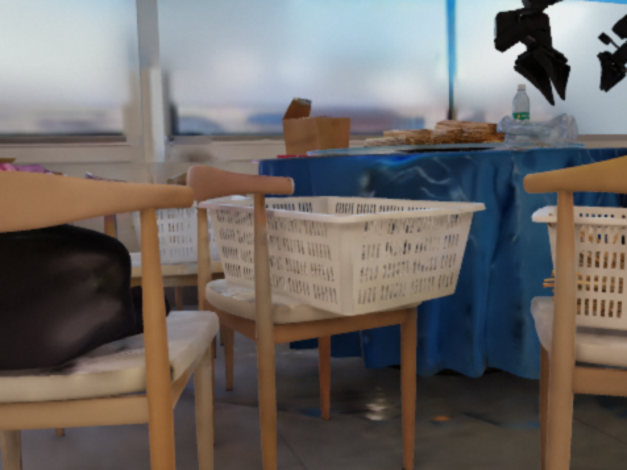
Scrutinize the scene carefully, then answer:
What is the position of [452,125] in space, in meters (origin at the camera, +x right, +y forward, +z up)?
(0.527, 2.417, 0.415)

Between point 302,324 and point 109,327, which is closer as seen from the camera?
point 109,327

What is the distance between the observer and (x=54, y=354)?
0.901 meters

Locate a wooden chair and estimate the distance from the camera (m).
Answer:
(241, 307), 1.345 m

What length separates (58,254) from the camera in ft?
3.060

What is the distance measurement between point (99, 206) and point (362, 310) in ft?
1.914

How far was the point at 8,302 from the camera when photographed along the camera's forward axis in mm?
928

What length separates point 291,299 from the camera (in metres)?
1.342

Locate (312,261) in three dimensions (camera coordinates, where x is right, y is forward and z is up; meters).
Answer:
(-0.001, 1.264, -0.052)

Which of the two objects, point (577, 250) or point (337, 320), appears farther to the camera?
point (337, 320)

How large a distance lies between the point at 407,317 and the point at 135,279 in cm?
92.8

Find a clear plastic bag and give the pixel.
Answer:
(552,132)

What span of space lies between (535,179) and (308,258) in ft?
1.551

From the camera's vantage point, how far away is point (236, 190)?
1.283 meters

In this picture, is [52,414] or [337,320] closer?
[52,414]

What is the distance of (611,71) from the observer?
7.103ft

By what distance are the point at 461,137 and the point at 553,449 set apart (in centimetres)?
146.4

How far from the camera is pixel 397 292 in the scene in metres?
1.295

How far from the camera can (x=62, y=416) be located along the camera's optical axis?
2.974 ft
